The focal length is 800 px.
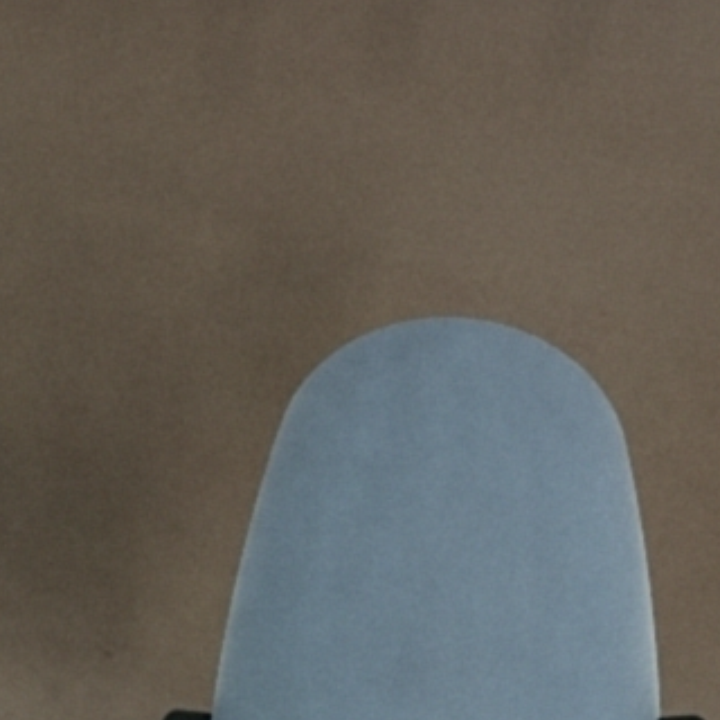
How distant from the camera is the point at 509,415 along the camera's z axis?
0.416ft

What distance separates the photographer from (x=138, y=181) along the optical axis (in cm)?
39.2

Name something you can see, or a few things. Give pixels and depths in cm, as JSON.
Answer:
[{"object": "blue cup", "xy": [509, 597], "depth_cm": 9.3}]

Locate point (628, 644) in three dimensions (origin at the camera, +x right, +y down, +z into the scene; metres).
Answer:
(0.035, 0.038, 0.097)

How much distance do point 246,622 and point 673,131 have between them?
0.312m

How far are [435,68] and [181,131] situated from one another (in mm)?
126

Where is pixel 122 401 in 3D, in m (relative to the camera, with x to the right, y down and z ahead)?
(-0.148, 0.026, 0.481)

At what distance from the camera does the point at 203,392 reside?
18.45 inches

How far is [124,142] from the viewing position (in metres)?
0.379

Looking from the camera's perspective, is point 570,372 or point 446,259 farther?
point 446,259

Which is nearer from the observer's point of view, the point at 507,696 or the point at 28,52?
the point at 507,696

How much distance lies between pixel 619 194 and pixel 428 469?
28.5cm

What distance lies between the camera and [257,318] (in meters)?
0.433

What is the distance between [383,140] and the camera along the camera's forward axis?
0.359 m

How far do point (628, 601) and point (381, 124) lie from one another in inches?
11.34

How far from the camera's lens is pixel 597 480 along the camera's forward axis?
0.123 metres

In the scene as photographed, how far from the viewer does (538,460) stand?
0.118 meters

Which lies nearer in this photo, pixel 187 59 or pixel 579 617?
pixel 579 617
